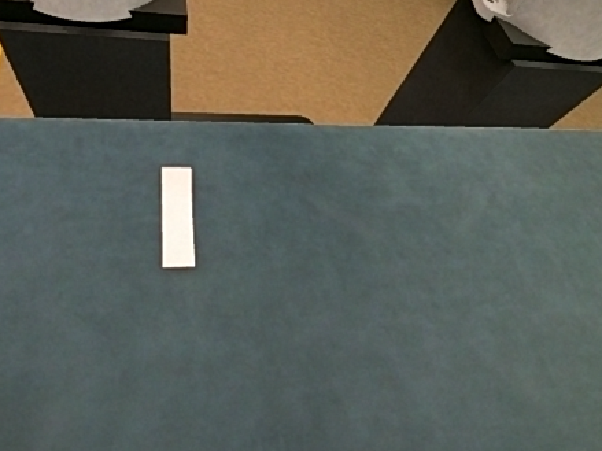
I need to know which is nearer the camera, pixel column 414, row 228 or the white strip at column 183, row 195.
the white strip at column 183, row 195
which of pixel column 557, row 292 and pixel column 276, row 303 does the camera see from farther away
pixel column 557, row 292
I'd like the distance from the camera to pixel column 477, row 285. I need it in inches.
10.4 inches
Quick one: depth of pixel column 141, row 158 (inches)?
9.0 inches
the depth at pixel column 157, row 305 (inches)?
7.2 inches
Report the depth value at pixel column 534, row 98. I need it in inches.
19.3 inches
